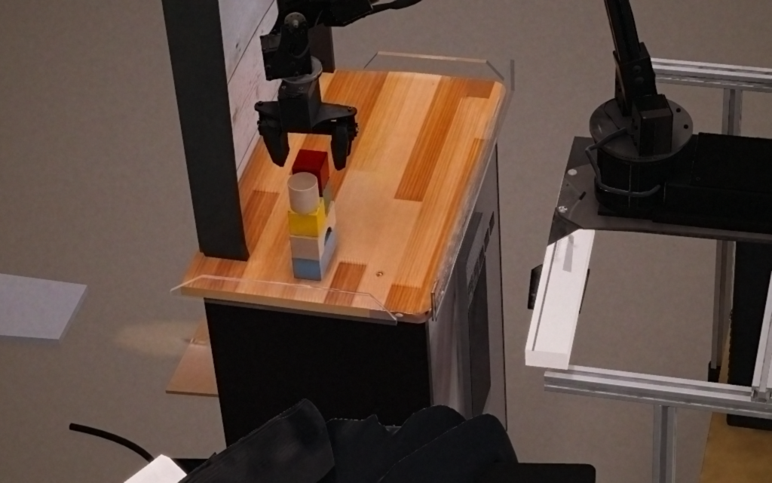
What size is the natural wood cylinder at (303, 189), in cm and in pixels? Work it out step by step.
Real span ≈ 4.1 cm
Edge pixels: (301, 172), (306, 214)
Apparent span = √((306 - 301)² + (214 - 172)²) = 42 px
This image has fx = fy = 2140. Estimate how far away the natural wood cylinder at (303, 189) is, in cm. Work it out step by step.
Depth = focal length × real span / apparent span = 2140 × 4.1 / 42 = 208.9 cm
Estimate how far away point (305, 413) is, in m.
2.000
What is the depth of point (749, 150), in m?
2.147
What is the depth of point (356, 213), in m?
2.219
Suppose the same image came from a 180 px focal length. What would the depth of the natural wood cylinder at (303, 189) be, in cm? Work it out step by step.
Depth = focal length × real span / apparent span = 180 × 4.1 / 42 = 17.6 cm
